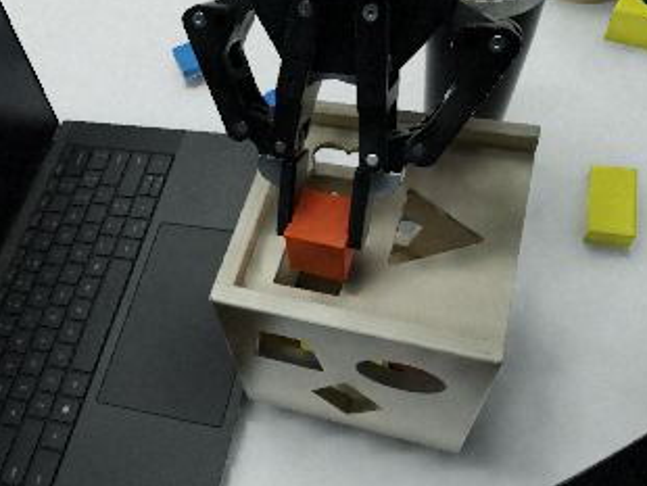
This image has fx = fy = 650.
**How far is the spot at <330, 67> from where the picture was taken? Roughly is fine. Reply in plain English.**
Roughly 11 inches.

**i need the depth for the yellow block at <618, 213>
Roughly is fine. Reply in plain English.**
Maybe 19 inches.

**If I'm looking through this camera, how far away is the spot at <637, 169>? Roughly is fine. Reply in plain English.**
Roughly 21 inches.

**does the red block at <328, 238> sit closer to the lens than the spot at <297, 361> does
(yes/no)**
Yes

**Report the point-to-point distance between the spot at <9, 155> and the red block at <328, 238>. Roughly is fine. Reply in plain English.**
13 inches or so.

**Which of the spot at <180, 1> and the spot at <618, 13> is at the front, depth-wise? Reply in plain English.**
The spot at <618, 13>, it seems.

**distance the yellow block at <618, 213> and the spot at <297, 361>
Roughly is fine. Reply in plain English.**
Around 10 inches.

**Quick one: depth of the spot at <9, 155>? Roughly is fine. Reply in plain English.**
The spot at <9, 155> sits about 20 inches away.

